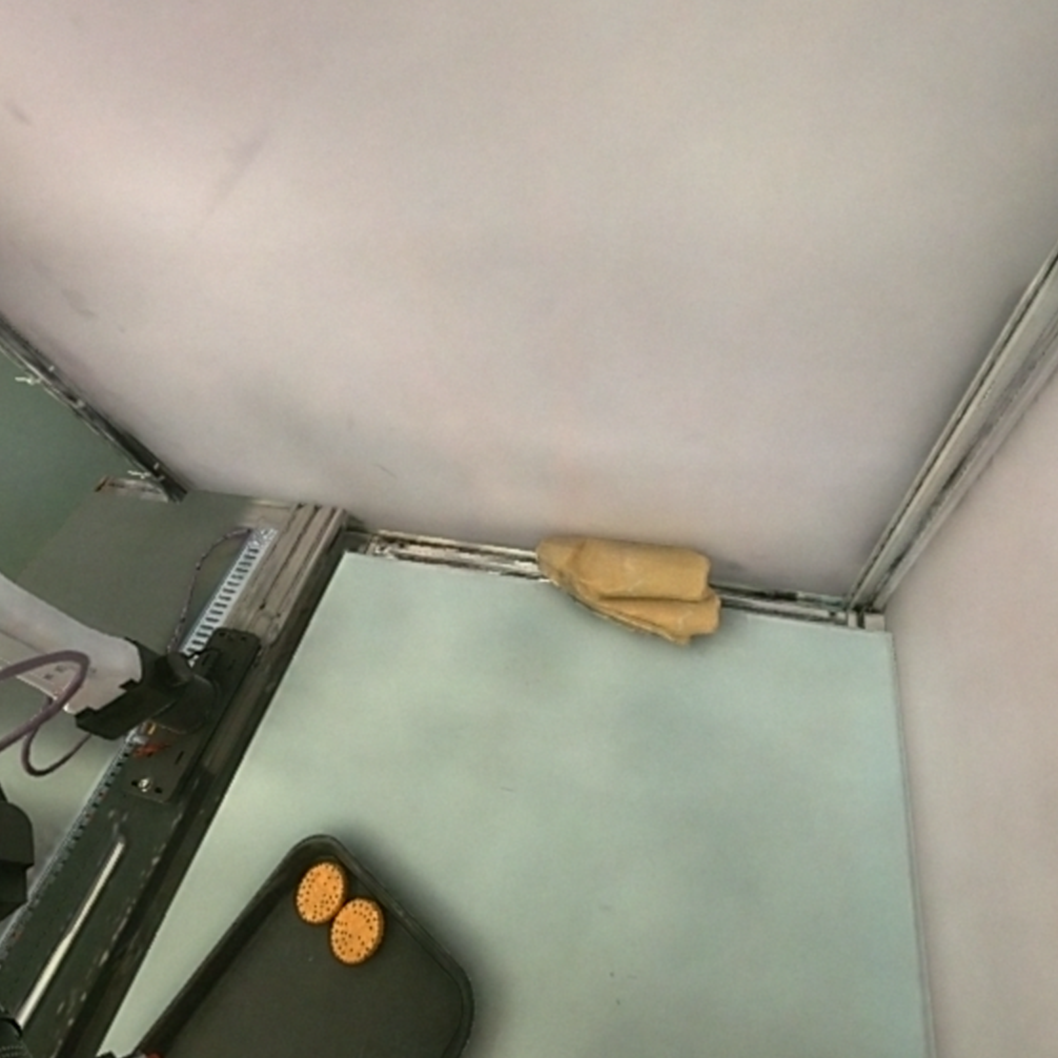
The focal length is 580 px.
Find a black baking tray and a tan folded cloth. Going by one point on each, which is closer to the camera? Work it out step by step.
Black baking tray: pixel (277, 988), depth ≈ 53.9 cm
Tan folded cloth: pixel (618, 572), depth ≈ 70.2 cm
Comparison: 53.9 < 70.2
Closer: black baking tray
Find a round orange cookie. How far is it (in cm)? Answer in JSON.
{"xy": [325, 893], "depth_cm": 56.9}
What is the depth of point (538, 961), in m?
0.524
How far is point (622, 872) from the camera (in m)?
0.554
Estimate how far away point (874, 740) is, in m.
0.588
